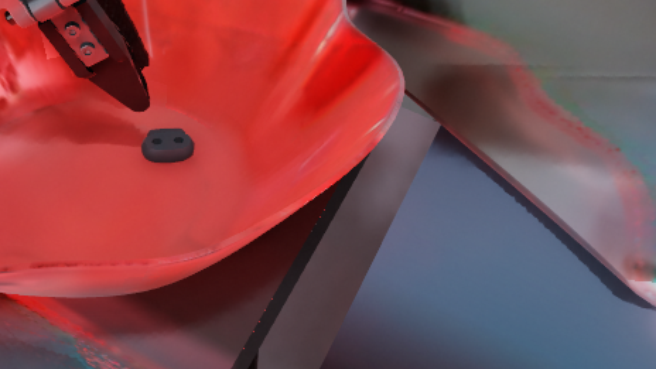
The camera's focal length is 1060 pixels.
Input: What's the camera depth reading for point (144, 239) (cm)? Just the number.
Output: 40.7
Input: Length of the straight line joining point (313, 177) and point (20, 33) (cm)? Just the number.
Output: 16.2
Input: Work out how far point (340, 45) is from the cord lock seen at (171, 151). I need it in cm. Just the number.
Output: 8.3
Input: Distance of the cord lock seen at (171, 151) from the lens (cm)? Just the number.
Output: 43.8
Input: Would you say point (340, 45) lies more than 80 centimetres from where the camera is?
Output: no
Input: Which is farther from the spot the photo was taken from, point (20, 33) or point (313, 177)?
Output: point (20, 33)
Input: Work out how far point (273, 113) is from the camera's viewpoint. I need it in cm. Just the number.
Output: 44.3
